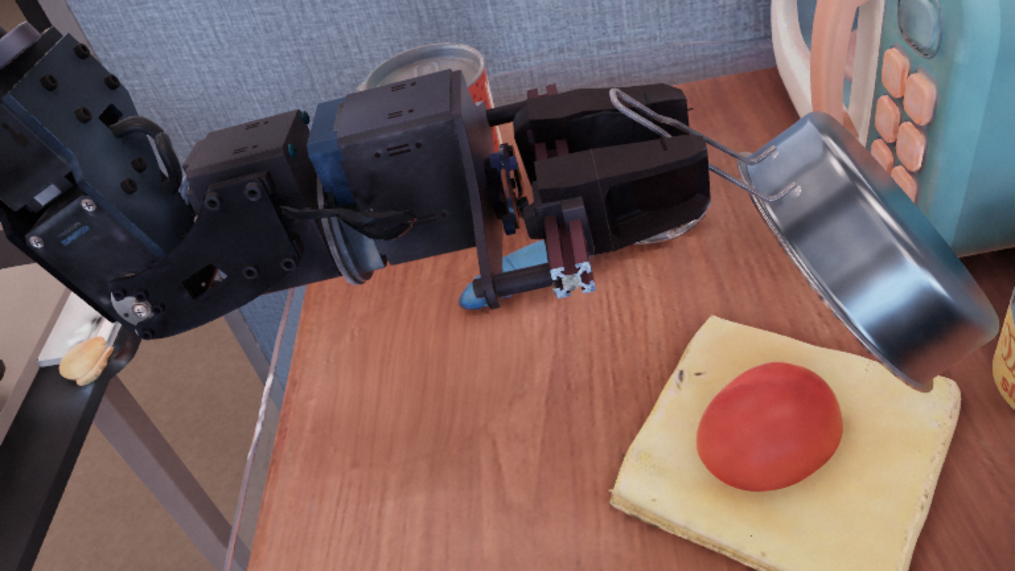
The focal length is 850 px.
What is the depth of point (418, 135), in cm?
22.6
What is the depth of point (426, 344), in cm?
41.7
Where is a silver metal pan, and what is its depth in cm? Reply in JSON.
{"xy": [920, 323], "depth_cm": 23.7}
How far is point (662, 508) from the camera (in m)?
0.32
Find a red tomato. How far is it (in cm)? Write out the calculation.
Location: (772, 402)
Opposite edges: (711, 472), (828, 384)
Size in the image = √((828 − 711)² + (472 − 384)²) = 146 px
Actual size ≈ 5.6 cm
Depth = focal length × actual size / size in the image = 850 × 5.6 / 146 = 32.6 cm
